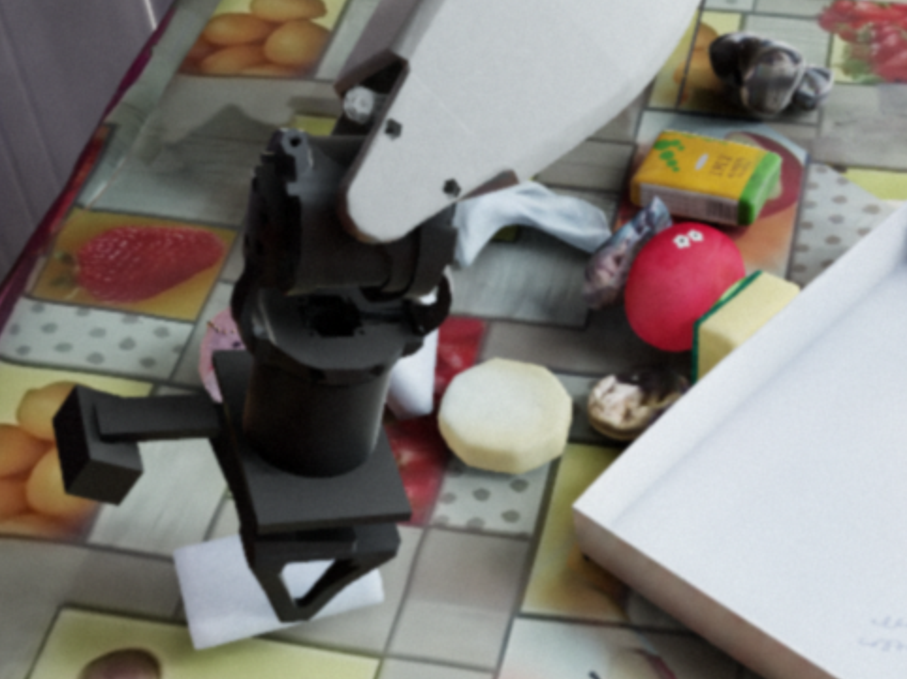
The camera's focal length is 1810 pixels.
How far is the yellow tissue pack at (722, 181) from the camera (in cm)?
105.4
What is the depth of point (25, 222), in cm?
160.4
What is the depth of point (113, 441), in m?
0.73
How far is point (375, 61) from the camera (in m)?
0.67
